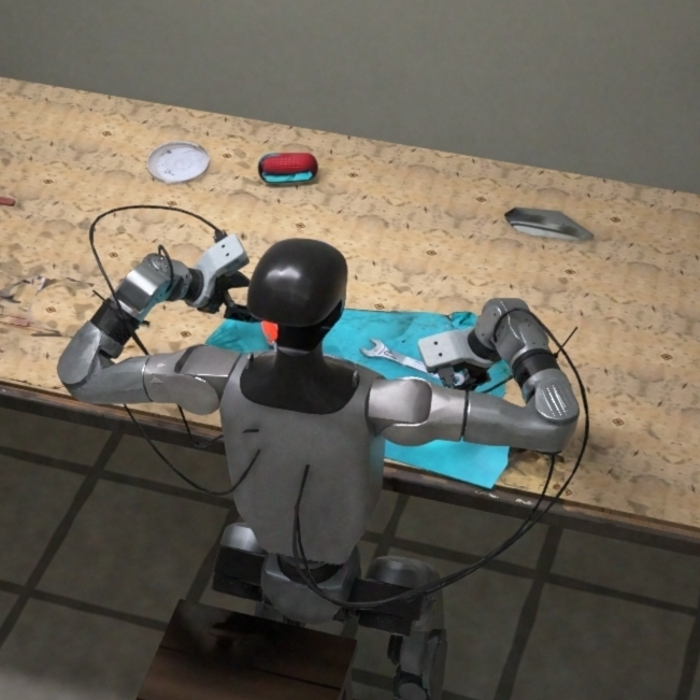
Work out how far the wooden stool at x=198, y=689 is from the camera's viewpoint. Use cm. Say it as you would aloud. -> two hundred thirty-nine centimetres
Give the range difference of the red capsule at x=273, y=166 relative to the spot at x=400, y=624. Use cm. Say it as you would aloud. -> thirty-nine centimetres
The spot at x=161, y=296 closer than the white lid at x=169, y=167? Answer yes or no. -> yes
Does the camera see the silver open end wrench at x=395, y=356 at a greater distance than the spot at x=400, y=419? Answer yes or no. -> yes
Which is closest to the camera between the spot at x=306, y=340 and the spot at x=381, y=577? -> the spot at x=306, y=340
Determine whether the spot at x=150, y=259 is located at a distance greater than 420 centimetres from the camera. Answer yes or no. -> no
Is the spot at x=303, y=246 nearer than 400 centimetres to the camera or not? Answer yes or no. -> yes
